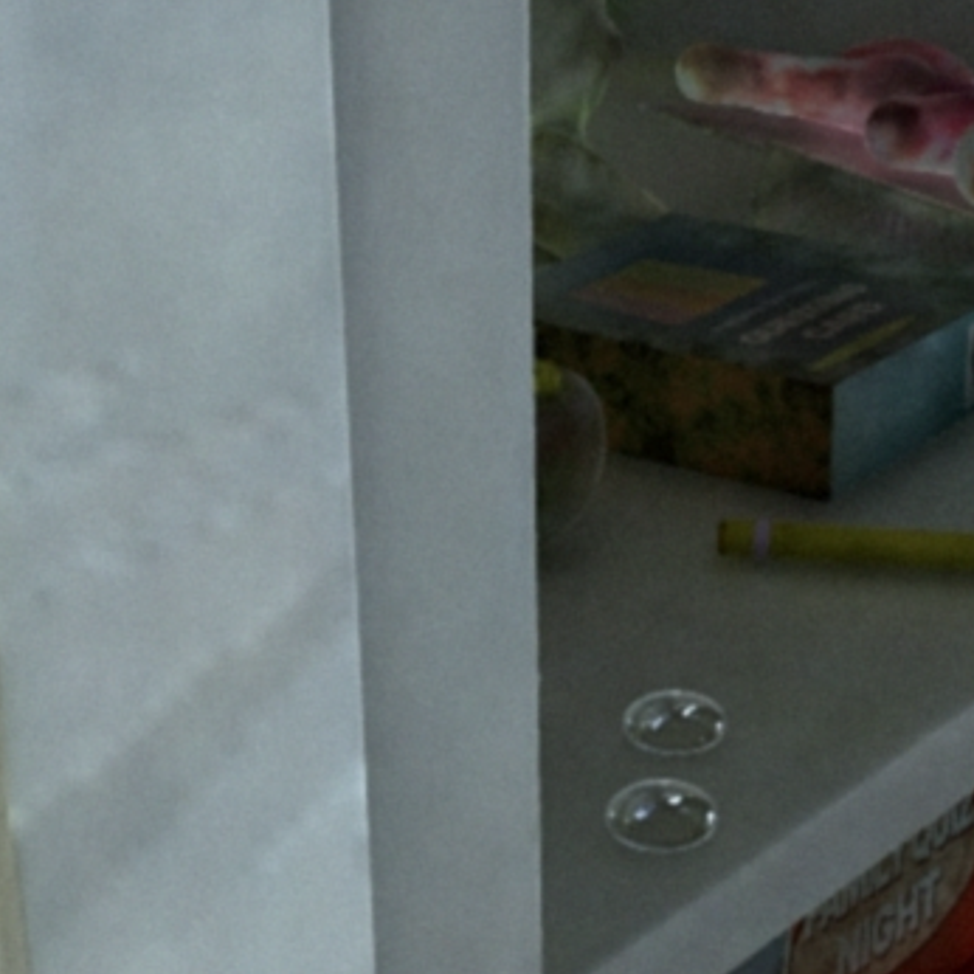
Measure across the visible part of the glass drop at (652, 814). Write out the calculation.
Physical size: about 2.0 cm
Opposite edges: (605, 814), (717, 814)
Apparent size = 717 - 605 = 112 px
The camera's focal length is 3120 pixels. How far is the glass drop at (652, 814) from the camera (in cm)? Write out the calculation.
Depth = focal length * physical size / apparent size = 3120 * 2.0 / 112 = 55.7 cm
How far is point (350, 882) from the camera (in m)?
0.393
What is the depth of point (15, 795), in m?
0.343
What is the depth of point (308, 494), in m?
0.365
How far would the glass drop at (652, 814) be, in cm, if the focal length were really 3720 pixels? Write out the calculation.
Depth = focal length * physical size / apparent size = 3720 * 2.0 / 112 = 66.4 cm
